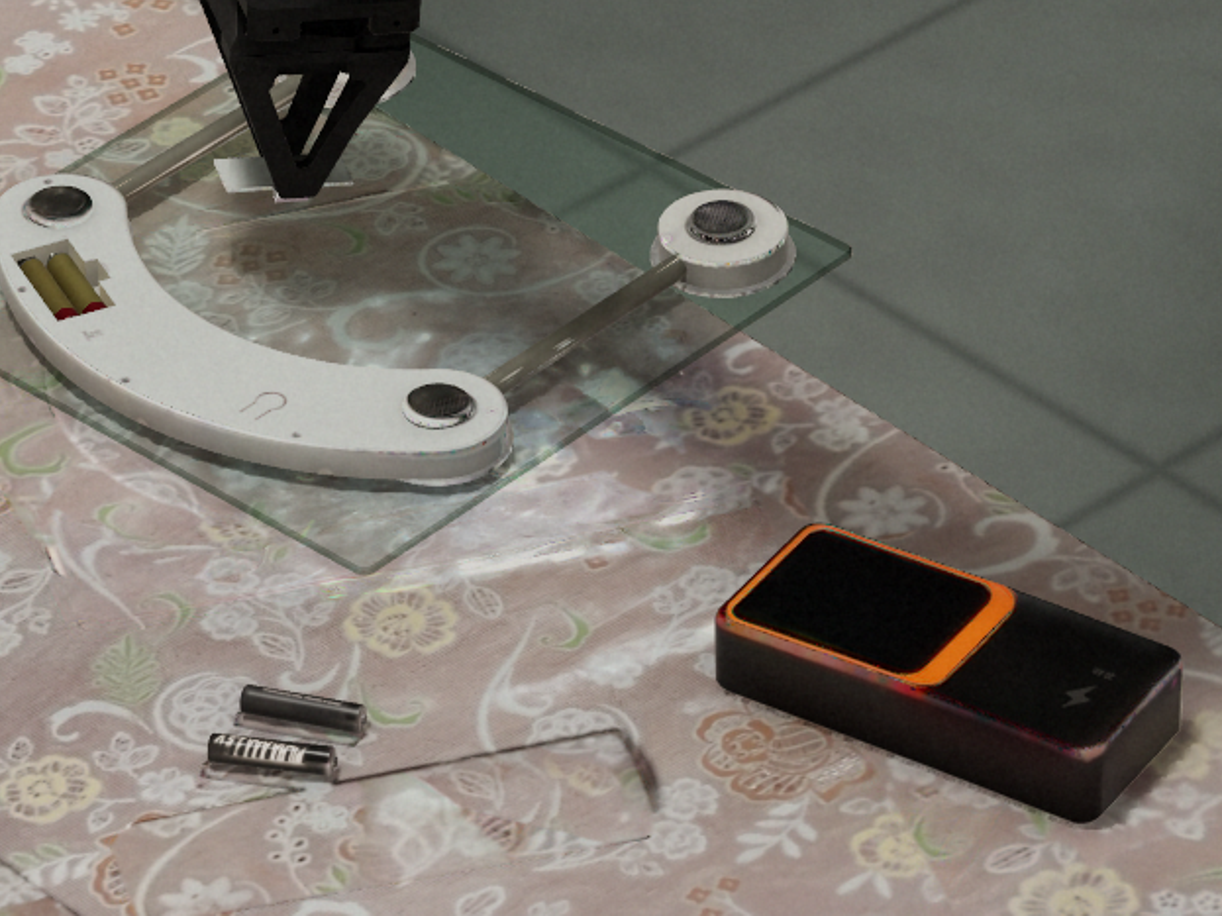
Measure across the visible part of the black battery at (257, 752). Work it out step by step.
Real size ~ 4.5 cm
Opposite edges: (208, 747), (337, 761)
Size in the image = sqrt((337 - 208)**2 + (761 - 747)**2) = 130 px
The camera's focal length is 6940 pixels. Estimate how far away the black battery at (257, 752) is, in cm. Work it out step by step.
Depth = focal length * real size / size in the image = 6940 * 4.5 / 130 = 240.2 cm
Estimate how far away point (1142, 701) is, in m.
2.328
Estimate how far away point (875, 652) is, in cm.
235.5
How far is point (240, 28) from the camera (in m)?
2.518
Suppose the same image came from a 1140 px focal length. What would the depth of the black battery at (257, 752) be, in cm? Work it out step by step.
Depth = focal length * real size / size in the image = 1140 * 4.5 / 130 = 39.5 cm
